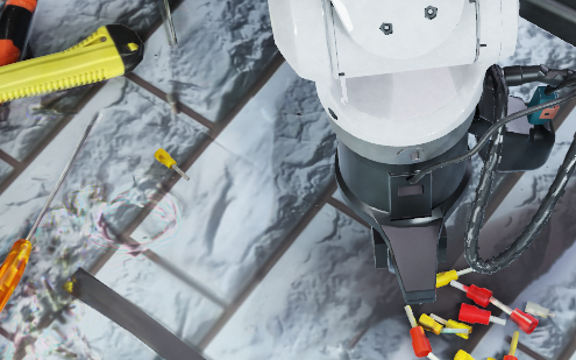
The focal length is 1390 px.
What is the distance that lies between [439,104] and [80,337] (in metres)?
0.325

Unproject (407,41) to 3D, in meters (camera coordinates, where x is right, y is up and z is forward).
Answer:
(0.049, 0.057, 0.575)

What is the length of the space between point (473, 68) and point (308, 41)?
96mm

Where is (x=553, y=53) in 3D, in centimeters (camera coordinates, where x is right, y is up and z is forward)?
(17.9, 8.6, 94.8)

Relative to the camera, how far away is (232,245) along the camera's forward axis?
89.6 centimetres

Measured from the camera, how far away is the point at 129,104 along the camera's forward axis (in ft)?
3.142

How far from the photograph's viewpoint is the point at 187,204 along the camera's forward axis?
914 millimetres

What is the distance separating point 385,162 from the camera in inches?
26.79

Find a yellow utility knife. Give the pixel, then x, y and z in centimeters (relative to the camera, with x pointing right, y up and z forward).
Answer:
[118,40], at (-11.9, 9.7, 97.1)

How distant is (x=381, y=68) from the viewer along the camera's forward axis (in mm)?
609

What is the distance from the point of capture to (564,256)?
0.872 m

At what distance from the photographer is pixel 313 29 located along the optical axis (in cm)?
58.9

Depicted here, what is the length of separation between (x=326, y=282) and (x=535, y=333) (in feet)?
0.434

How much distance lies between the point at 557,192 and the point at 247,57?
1.121 ft

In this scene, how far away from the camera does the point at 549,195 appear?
68.1 centimetres
